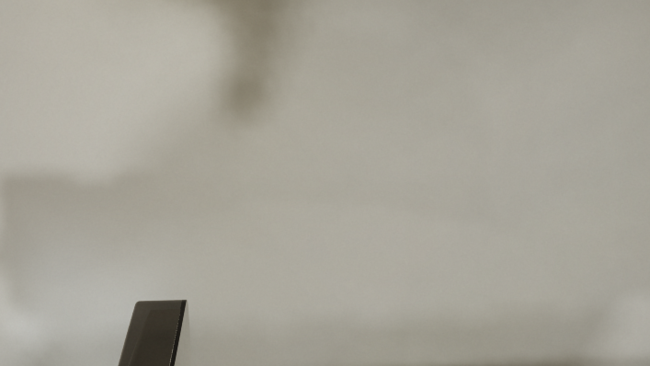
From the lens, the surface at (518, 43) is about 8.2 inches away.
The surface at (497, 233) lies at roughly 8.7 inches from the camera.
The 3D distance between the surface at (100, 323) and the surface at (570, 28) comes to 4.3 inches.
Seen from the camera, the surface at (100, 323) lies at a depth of 8.6 inches.
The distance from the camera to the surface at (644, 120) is 8.5 inches.
